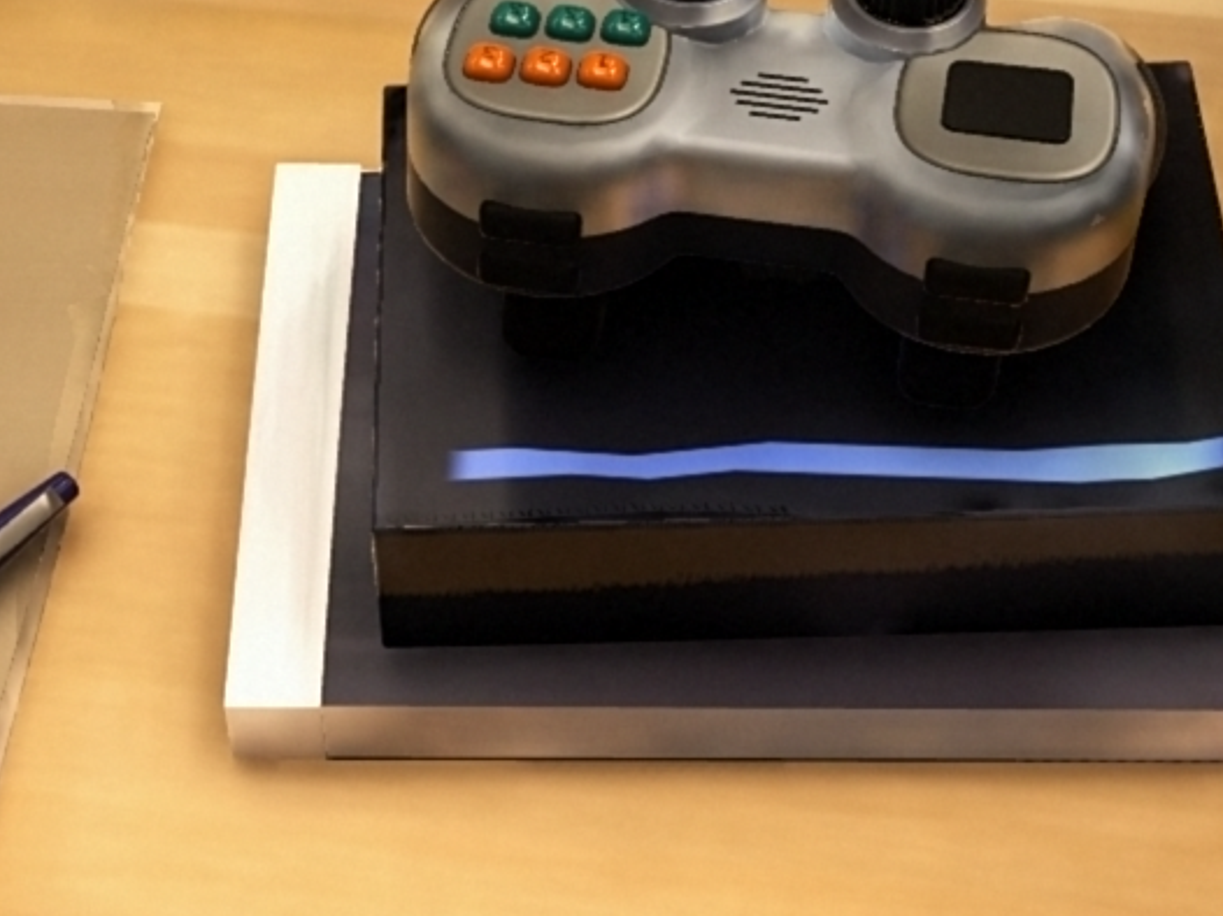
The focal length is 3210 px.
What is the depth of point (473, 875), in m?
0.64
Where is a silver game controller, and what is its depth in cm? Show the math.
Pixel: (545, 159)
Edge pixels: (407, 120), (1141, 208)
Apparent size = √((1141 - 407)² + (208 - 120)²) = 739 px
Physical size ≈ 13.7 cm
Depth = focal length × physical size / apparent size = 3210 × 13.7 / 739 = 59.5 cm
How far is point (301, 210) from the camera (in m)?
0.72
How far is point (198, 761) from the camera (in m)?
0.66
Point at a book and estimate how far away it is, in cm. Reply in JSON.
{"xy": [756, 693], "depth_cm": 63.9}
